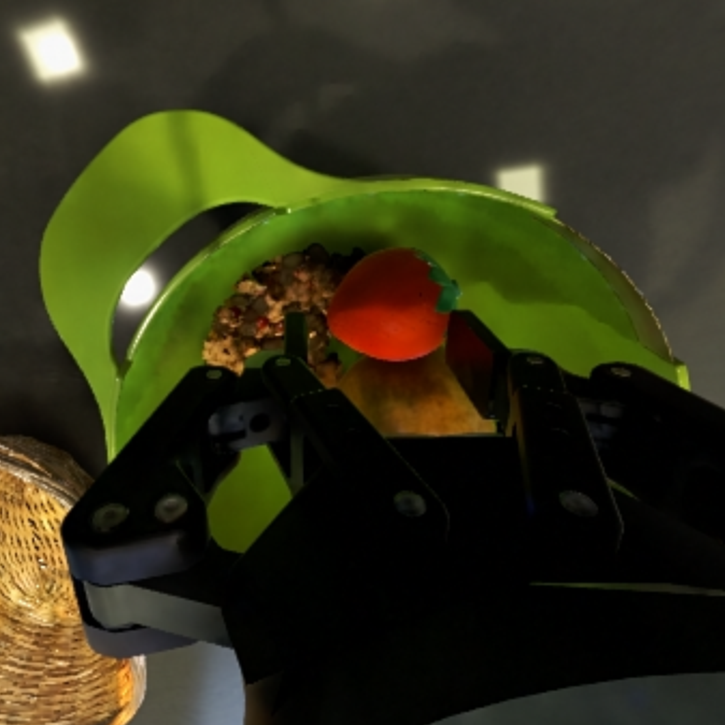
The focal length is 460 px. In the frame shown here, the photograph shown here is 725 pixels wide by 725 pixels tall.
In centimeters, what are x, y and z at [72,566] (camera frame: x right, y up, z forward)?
(-4.8, -3.2, 7.0)

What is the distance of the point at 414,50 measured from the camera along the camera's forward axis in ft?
0.583

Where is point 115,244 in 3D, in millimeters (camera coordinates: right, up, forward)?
(-73, 35, 116)

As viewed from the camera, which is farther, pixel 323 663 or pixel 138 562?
pixel 138 562

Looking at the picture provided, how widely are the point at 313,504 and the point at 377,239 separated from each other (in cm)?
14.1

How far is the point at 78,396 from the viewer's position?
227mm

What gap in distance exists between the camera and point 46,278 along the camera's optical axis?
121mm

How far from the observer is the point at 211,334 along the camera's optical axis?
0.189 m

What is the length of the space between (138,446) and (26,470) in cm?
13.8

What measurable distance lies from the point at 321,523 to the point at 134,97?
0.185 m

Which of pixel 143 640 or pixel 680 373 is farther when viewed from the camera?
pixel 680 373

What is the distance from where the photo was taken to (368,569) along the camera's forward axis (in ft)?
0.243

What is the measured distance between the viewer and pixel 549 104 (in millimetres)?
200

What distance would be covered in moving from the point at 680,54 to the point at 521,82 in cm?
6.3

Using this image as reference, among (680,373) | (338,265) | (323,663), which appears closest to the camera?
(323,663)

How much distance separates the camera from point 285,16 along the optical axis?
0.161m

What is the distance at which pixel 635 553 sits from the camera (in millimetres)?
84
